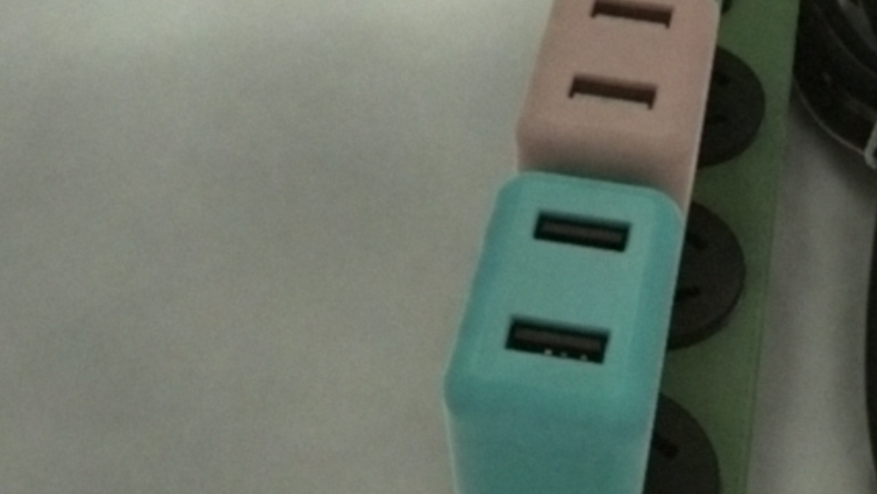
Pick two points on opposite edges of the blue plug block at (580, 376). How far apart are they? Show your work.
Real span ~ 2.6 cm
Endpoints: (449, 356), (656, 389)
Apparent span = sqrt((656 - 449)**2 + (389 - 356)**2) = 210 px
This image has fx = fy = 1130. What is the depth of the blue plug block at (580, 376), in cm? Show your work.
Depth = focal length * real span / apparent span = 1130 * 2.6 / 210 = 14.0 cm
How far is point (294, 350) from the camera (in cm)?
23.1
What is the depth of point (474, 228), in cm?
25.1
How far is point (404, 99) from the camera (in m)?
0.272
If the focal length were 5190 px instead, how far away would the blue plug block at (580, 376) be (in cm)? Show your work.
Depth = focal length * real span / apparent span = 5190 * 2.6 / 210 = 64.3 cm
